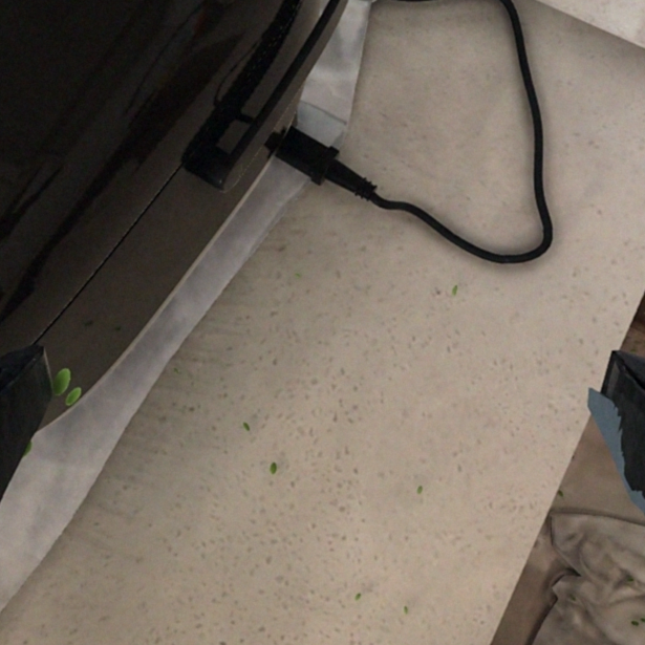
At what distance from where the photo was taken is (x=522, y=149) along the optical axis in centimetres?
41.7

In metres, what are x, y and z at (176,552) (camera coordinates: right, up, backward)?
(-0.086, -0.135, -0.367)

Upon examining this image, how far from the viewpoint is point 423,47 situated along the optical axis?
0.433 metres

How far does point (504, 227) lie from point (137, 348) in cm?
24.8

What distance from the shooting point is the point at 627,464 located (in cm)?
9.3

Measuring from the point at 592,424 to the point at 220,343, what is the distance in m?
0.388

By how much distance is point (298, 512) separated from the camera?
0.371 metres

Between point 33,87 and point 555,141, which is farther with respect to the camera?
point 555,141

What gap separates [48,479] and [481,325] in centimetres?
28.0

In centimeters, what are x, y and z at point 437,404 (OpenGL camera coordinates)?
(7.1, -5.0, -38.4)

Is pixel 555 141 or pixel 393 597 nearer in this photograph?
pixel 393 597

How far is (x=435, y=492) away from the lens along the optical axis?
37.3 cm

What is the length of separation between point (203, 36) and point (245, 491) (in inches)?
10.12

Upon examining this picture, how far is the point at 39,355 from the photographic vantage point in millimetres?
101

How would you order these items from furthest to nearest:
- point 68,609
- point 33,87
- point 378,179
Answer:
point 378,179
point 68,609
point 33,87

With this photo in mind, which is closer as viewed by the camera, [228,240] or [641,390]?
[641,390]

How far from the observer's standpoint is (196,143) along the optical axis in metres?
0.237

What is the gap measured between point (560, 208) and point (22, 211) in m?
0.334

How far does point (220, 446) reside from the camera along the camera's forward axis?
1.244 ft

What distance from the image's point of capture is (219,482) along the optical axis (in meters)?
0.375

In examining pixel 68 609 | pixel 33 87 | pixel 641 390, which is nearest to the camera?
pixel 641 390

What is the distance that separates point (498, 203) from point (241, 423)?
0.717 ft

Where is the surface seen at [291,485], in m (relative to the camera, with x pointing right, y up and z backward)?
(-0.019, -0.098, -0.374)
